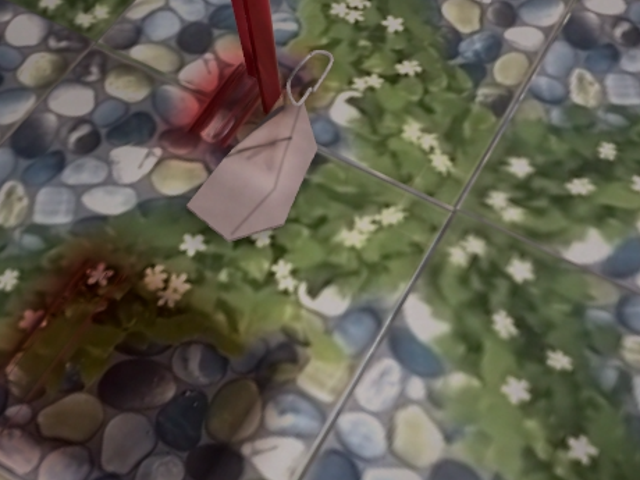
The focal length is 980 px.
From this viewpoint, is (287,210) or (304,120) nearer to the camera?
(287,210)

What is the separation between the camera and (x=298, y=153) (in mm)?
910

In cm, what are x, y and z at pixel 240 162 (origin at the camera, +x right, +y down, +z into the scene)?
(-7.3, -7.1, 89.2)

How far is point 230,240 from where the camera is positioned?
2.798ft

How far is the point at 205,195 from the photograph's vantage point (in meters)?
0.870

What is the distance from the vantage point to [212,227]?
857mm

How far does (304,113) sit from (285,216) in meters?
0.123

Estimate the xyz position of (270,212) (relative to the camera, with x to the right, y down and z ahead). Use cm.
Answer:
(-4.4, -2.5, 87.2)

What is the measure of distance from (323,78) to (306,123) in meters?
0.062

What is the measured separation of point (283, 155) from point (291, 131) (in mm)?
32

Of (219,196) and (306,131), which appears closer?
(219,196)

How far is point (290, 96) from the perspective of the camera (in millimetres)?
949

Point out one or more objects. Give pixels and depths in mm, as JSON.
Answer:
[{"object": "folded paper", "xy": [281, 157], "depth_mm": 900}]

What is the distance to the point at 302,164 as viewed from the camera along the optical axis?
905 mm

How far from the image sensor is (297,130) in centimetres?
92.6

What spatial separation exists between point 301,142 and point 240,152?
6.0 centimetres

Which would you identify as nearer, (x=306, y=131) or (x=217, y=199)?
(x=217, y=199)

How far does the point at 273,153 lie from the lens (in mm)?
900
